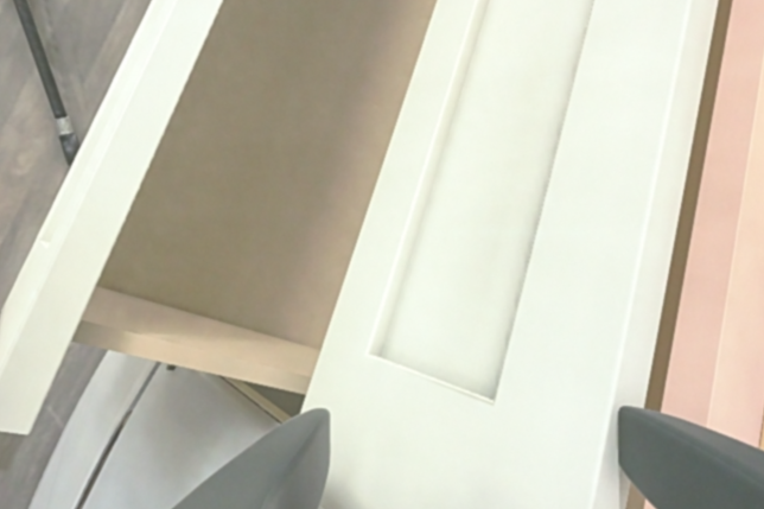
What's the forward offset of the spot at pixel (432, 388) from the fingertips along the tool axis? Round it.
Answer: About 5 cm, forward only.
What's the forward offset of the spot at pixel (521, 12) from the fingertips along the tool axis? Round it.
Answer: About 11 cm, forward only.
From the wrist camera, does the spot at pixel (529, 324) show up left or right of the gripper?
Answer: For the spot at pixel (529, 324), it's right.
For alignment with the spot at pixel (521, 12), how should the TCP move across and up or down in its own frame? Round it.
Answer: It's 4 cm right and 16 cm up in the gripper's frame.
